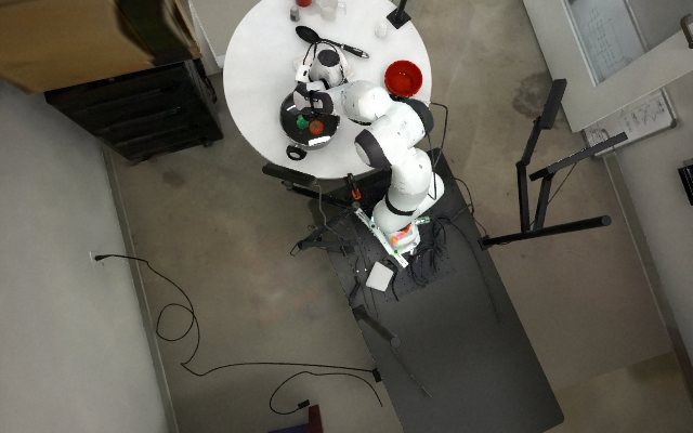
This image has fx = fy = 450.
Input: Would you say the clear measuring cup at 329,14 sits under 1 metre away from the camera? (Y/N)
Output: N
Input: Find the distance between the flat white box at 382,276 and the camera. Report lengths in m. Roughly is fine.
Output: About 1.8 metres
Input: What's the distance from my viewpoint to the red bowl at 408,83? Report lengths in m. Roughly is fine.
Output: About 2.0 metres
